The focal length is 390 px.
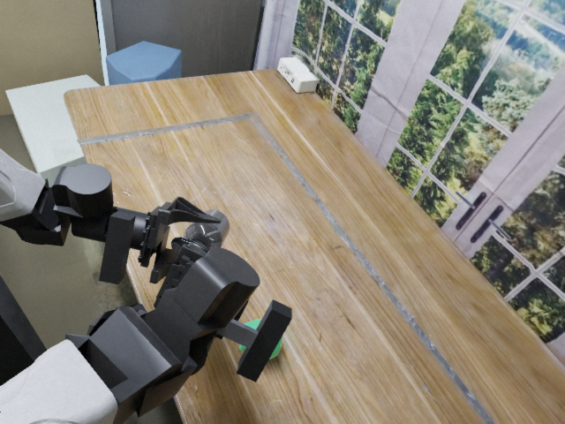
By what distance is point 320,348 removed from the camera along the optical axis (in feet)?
2.428

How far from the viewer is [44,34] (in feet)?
6.391

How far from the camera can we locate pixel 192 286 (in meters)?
0.338

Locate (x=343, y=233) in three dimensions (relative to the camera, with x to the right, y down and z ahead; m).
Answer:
(0.146, 0.051, 0.936)

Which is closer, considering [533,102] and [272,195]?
[533,102]

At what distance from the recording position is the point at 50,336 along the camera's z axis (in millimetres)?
1470

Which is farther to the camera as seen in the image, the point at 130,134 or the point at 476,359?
the point at 130,134

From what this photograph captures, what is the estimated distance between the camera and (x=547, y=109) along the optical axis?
73.5 cm

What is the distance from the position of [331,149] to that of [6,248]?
4.723 ft

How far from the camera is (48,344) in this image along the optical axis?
4.767 ft

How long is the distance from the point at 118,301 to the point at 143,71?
1.181 m

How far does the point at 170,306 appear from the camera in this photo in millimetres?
343

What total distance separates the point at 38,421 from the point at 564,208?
0.878 meters

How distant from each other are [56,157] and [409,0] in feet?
4.997

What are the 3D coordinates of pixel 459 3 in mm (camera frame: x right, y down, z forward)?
(364, -430, 811)

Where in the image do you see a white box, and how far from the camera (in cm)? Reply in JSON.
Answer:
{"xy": [300, 73], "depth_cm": 127.6}

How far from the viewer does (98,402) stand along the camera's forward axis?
0.856 feet
